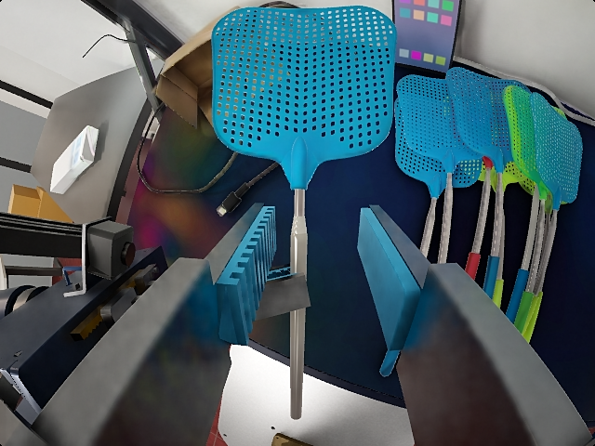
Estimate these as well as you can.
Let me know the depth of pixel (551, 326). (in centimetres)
15.9 centimetres
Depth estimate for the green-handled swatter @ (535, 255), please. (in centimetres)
16.2 centimetres
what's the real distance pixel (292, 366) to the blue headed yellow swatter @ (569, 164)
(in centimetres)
32.7 centimetres
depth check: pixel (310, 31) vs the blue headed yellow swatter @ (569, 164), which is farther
the blue headed yellow swatter @ (569, 164)
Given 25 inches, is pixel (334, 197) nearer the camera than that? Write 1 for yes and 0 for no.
1
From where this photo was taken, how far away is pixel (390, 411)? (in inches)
17.8 inches
